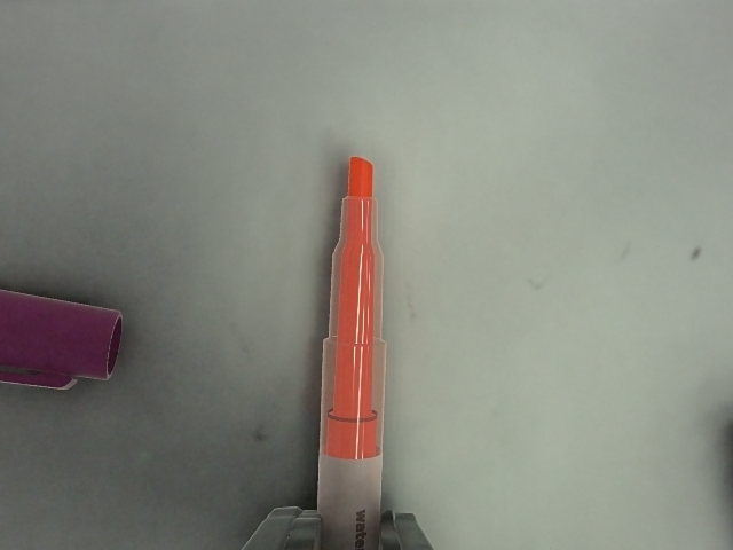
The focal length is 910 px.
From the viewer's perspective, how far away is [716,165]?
148 mm

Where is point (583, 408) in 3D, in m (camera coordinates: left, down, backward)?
(-0.036, 0.022, -0.153)

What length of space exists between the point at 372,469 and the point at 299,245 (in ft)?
0.121

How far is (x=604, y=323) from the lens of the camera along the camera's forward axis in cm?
15.1

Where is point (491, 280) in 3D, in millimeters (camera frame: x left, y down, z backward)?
(-20, 1, -149)

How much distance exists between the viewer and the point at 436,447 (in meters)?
0.153

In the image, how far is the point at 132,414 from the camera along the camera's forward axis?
0.488ft

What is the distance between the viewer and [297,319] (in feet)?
0.485

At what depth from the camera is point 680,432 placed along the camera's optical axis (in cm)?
15.5

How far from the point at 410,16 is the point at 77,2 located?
0.167 ft

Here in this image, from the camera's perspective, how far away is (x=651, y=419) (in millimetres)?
154

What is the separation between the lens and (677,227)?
0.149m

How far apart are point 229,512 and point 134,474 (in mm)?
17
